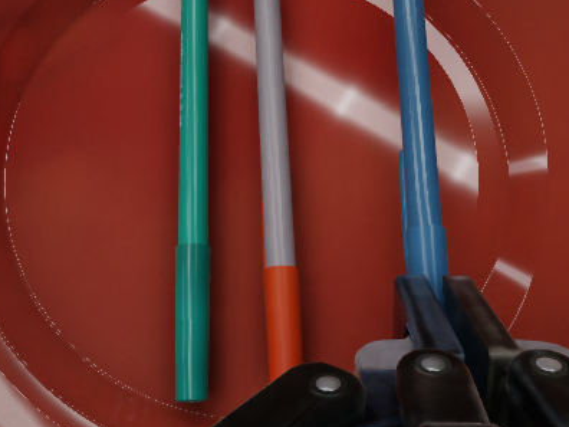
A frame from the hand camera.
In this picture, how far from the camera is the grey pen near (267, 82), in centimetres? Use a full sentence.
The camera sees the grey pen near (267, 82) at a depth of 21.1 centimetres.

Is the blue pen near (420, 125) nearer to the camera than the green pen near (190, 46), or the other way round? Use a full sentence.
The nearer to the camera, of the green pen near (190, 46) and the blue pen near (420, 125), is the blue pen.

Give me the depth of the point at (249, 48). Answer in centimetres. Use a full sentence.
From where the picture was taken, the point at (249, 48) is about 22.5 centimetres away.

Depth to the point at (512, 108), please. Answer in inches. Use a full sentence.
The point at (512, 108) has a depth from the camera of 8.6 inches.

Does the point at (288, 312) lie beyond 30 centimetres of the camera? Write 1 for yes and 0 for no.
0

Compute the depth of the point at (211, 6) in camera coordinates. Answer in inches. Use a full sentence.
The point at (211, 6) sits 9.0 inches from the camera.

